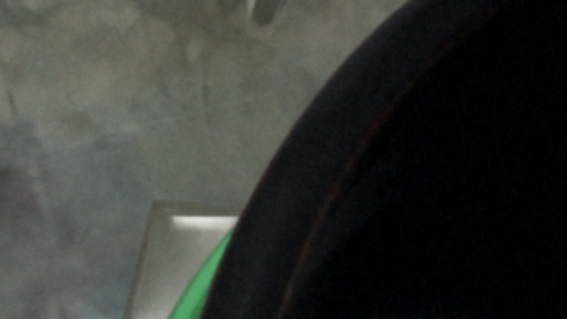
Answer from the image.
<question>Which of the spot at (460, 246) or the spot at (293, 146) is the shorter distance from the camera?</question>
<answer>The spot at (293, 146)</answer>
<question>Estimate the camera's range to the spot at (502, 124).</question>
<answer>About 20.8 centimetres</answer>
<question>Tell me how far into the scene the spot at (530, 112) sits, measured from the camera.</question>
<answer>About 20.7 centimetres</answer>
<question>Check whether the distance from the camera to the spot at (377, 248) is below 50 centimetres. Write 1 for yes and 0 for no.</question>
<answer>1</answer>
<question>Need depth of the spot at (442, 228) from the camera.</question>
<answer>About 27.6 centimetres</answer>
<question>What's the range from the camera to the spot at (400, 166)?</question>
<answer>About 18.9 centimetres</answer>
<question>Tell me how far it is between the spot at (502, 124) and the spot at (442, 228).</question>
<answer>About 7.5 centimetres</answer>
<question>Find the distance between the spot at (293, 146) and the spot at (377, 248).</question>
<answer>About 15.3 centimetres</answer>
